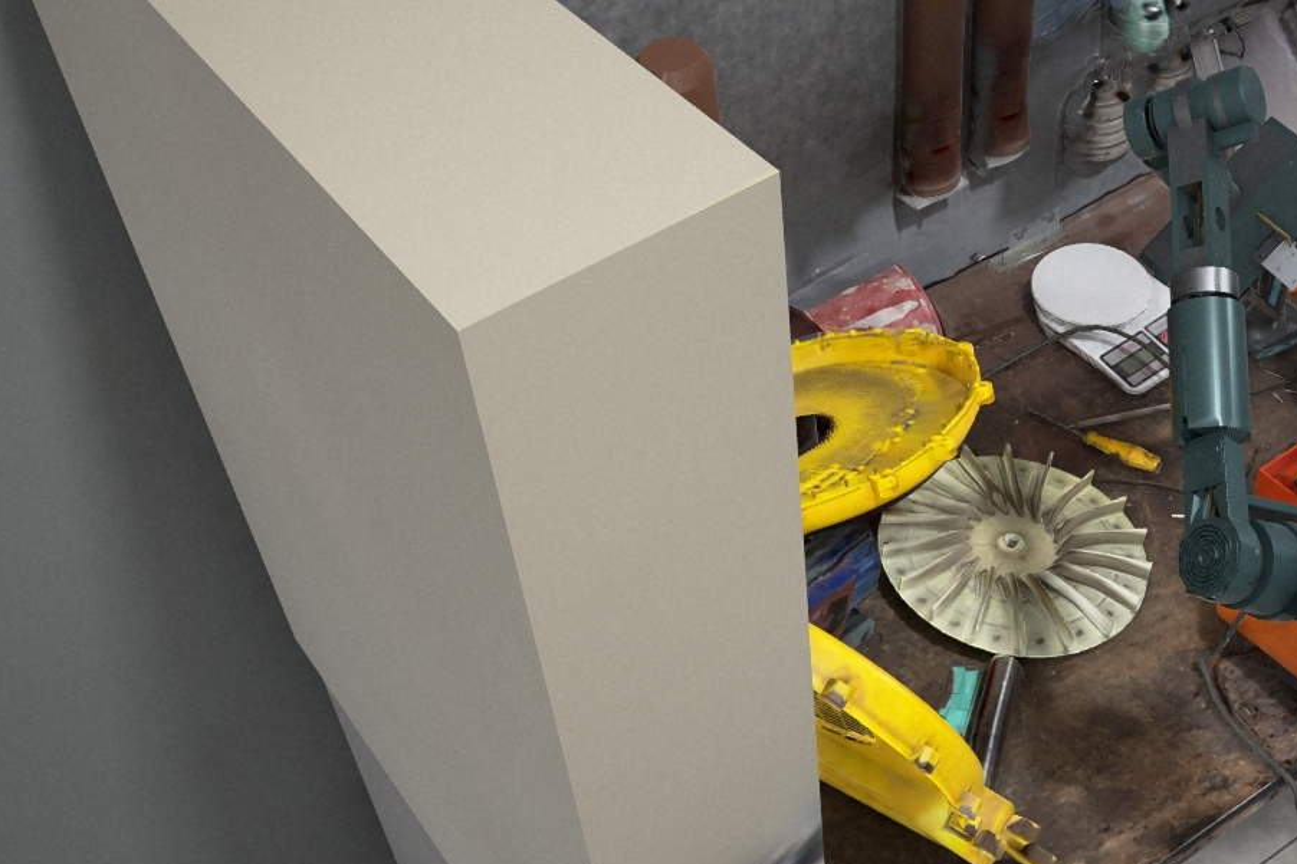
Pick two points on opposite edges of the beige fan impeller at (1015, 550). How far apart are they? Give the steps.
Actual size ≈ 26.7 cm
Opposite edges: (880, 523), (1147, 577)
Size in the image = √((1147 - 880)² + (577 - 523)²) = 272 px
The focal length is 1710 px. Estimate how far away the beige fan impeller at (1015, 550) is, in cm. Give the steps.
Distance = focal length · actual size / size in the image = 1710 · 26.7 / 272 = 167.9 cm
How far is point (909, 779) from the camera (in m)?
1.436
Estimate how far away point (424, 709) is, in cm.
121.0
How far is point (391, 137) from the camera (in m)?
0.768
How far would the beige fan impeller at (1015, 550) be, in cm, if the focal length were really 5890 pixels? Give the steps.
Distance = focal length · actual size / size in the image = 5890 · 26.7 / 272 = 578.2 cm
